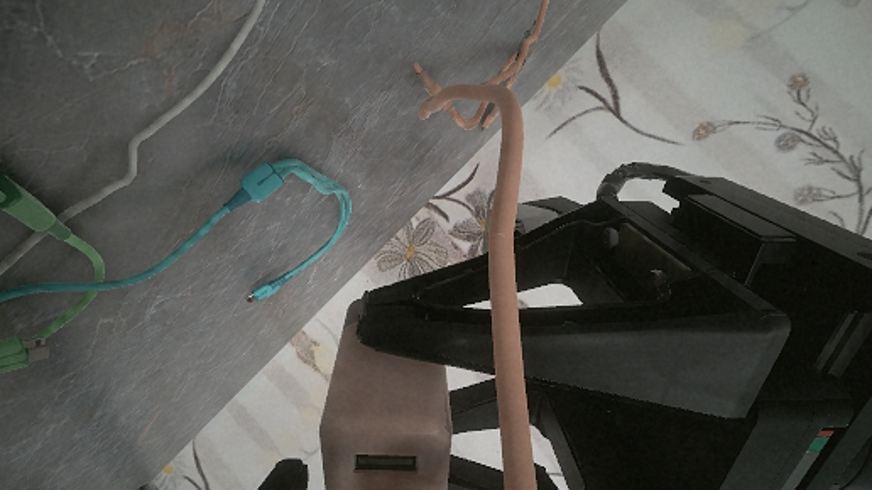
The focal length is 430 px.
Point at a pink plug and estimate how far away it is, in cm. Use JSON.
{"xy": [377, 426], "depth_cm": 8.1}
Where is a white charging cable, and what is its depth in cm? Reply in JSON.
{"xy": [232, 49], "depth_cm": 16.5}
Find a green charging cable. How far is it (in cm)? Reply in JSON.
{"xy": [21, 198], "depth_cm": 13.8}
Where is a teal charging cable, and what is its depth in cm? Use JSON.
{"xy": [252, 185], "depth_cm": 22.5}
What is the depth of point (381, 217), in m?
0.458
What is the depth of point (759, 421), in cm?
7.8
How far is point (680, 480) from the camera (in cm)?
9.8
